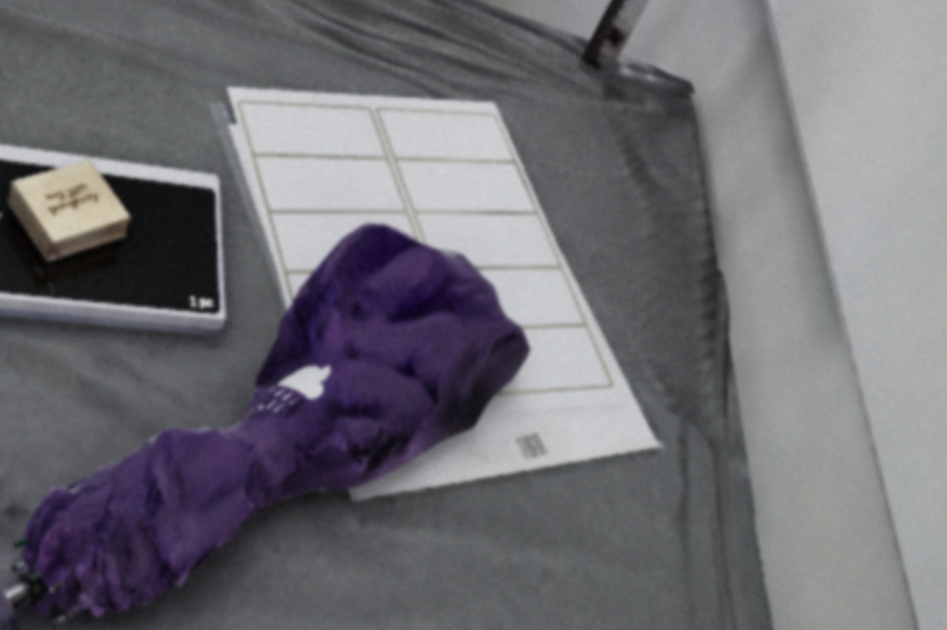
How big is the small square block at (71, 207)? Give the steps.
True size ~ 5.4 cm
Opposite edges: (23, 223), (114, 194)
Size in the image = sqrt((114 - 23)**2 + (223 - 194)**2) = 96 px
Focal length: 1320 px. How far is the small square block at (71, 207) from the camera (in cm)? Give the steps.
Distance = focal length * true size / size in the image = 1320 * 5.4 / 96 = 74.3 cm
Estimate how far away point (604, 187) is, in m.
1.028
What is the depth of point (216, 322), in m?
0.778
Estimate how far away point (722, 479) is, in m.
0.861
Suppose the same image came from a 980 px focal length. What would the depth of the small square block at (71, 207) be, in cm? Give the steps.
Distance = focal length * true size / size in the image = 980 * 5.4 / 96 = 55.1 cm
